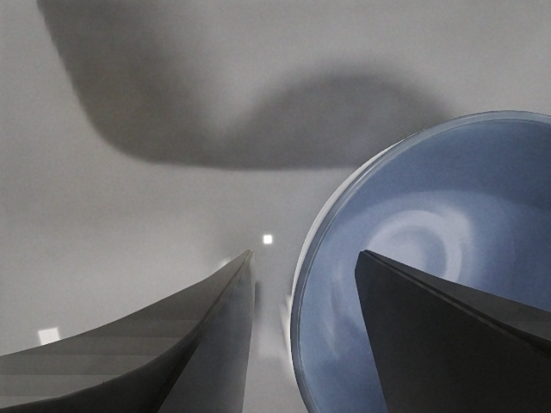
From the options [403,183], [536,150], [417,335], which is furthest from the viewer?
[403,183]

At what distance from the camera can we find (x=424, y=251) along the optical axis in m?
0.17

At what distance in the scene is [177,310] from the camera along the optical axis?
0.05 m

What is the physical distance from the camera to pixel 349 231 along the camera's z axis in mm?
155

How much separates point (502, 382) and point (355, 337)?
126 mm

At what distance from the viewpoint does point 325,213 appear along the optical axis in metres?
0.10

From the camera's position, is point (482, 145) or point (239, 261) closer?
point (239, 261)

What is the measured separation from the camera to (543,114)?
10.4cm

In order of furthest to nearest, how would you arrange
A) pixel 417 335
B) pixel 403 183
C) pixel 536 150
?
pixel 403 183, pixel 536 150, pixel 417 335

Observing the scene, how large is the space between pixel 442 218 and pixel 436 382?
0.388ft

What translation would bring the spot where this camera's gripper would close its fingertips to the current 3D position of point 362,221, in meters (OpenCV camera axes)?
(0.030, -0.010, 0.048)

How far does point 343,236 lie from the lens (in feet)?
0.51

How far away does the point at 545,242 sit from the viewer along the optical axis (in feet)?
0.50

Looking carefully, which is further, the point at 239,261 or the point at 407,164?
the point at 407,164

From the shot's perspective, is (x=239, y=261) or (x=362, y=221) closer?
(x=239, y=261)

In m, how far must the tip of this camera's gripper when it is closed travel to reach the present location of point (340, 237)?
0.05

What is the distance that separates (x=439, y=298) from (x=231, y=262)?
0.149 feet

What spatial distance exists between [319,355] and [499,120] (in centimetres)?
10.7

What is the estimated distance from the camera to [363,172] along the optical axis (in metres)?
0.10

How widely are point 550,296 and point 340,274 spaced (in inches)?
3.63

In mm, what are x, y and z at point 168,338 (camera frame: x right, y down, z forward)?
(-11, 14, 37)

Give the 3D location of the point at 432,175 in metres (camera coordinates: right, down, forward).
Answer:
(0.069, -0.013, 0.152)

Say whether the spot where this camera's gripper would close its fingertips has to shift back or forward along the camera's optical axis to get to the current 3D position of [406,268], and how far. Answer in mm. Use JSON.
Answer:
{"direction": "back", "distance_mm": 32}

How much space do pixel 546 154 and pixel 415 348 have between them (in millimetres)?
103

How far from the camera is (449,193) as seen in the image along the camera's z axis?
0.16m

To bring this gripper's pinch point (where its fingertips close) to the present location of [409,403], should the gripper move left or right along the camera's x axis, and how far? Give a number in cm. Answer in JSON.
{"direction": "right", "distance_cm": 1.8}

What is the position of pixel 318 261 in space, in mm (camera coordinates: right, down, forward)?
(18, 24, 149)
